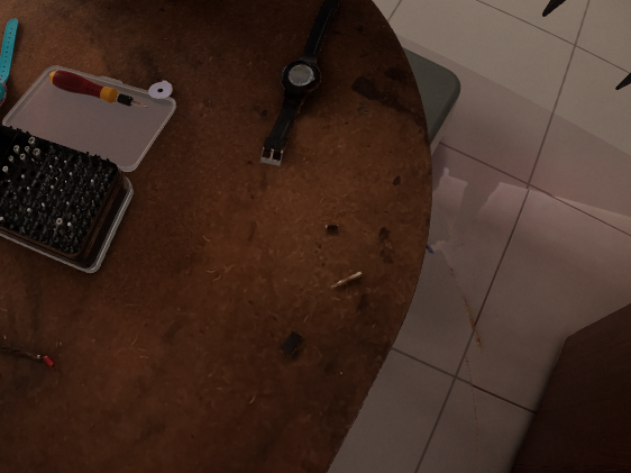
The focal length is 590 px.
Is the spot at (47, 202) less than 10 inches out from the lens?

no

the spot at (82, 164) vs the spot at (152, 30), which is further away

spot at (152, 30)

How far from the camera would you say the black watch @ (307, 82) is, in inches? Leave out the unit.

22.0

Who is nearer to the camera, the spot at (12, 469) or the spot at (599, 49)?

spot at (12, 469)

